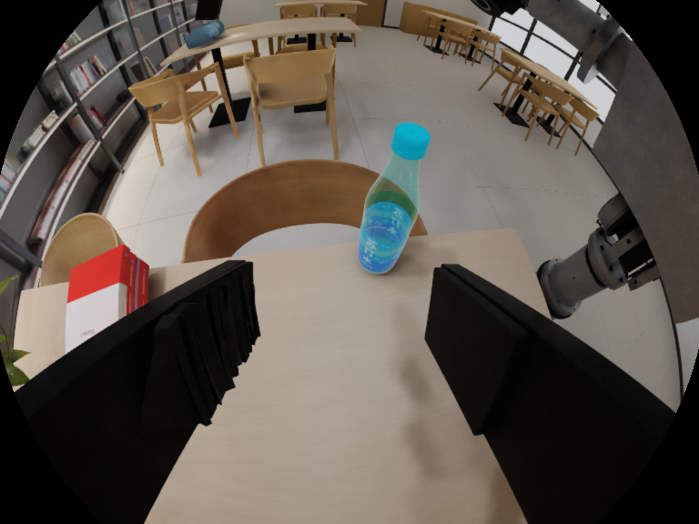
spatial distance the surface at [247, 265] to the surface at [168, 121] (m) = 1.694
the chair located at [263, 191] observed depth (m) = 0.492
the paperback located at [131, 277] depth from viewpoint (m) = 0.269
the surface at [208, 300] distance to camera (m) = 0.050
